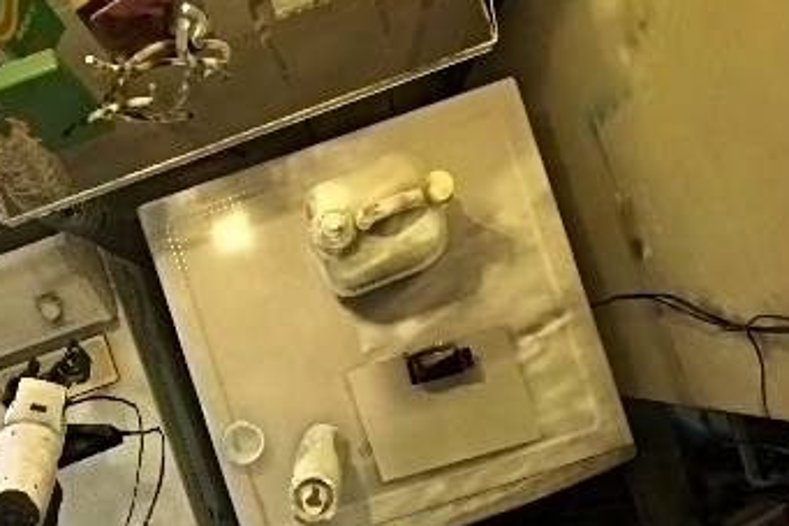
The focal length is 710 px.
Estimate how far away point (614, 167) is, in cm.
118.7
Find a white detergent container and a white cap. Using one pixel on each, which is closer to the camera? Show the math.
White detergent container: pixel (318, 466), depth ≈ 106.7 cm
White cap: pixel (251, 441), depth ≈ 123.0 cm
Comparison: 106.7 < 123.0
Closer to the camera: white detergent container
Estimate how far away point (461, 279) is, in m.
1.21
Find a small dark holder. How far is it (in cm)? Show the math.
Location: (445, 353)
Edge pixels: (407, 369), (471, 352)
Apparent size = √((471 - 407)² + (369 - 352)²) = 66 px
Real size ≈ 10.8 cm
Depth = focal length × real size / apparent size = 710 × 10.8 / 66 = 116.2 cm
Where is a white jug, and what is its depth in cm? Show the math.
Location: (362, 256)
Edge pixels: (312, 250), (425, 203)
Apparent size = √((425 - 312)² + (250 - 203)²) = 122 px
Real size ≈ 17.3 cm
Depth = focal length × real size / apparent size = 710 × 17.3 / 122 = 100.7 cm
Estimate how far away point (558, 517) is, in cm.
220.1
